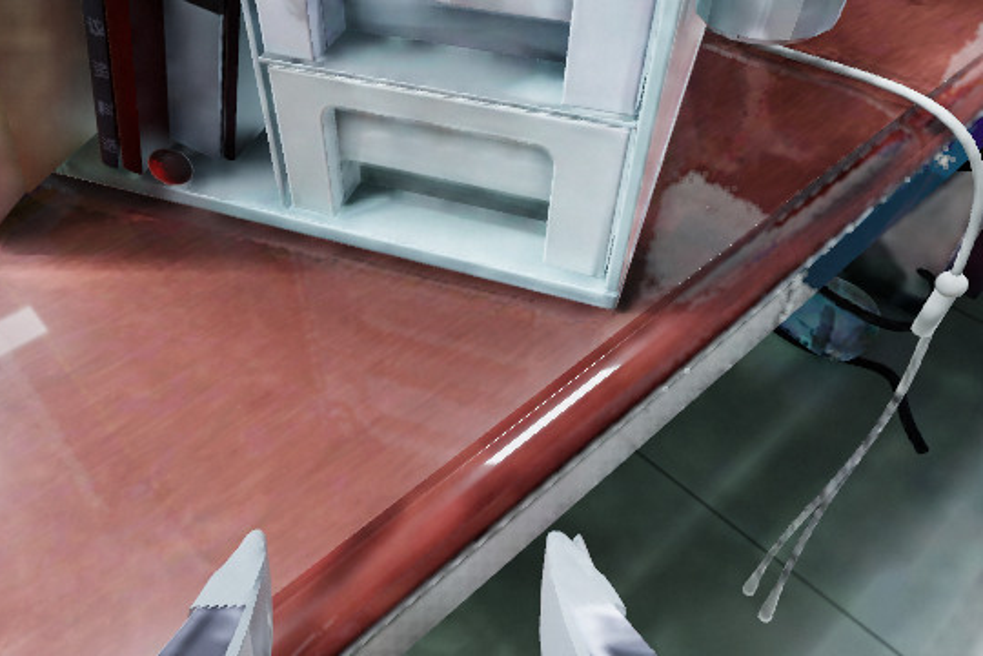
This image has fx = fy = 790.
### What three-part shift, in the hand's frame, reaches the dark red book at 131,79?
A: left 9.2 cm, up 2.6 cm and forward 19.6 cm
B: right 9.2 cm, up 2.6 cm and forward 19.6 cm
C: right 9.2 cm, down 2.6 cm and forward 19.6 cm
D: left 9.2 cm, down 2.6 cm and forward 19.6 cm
A

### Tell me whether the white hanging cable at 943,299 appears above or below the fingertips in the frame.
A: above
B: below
A

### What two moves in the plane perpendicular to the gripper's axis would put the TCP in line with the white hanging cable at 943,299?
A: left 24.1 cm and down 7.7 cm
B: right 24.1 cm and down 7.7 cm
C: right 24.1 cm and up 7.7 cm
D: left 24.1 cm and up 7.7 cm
B

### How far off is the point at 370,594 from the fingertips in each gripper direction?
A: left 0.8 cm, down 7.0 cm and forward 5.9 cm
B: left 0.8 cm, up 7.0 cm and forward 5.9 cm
A

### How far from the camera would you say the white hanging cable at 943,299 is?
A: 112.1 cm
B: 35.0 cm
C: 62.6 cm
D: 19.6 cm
B

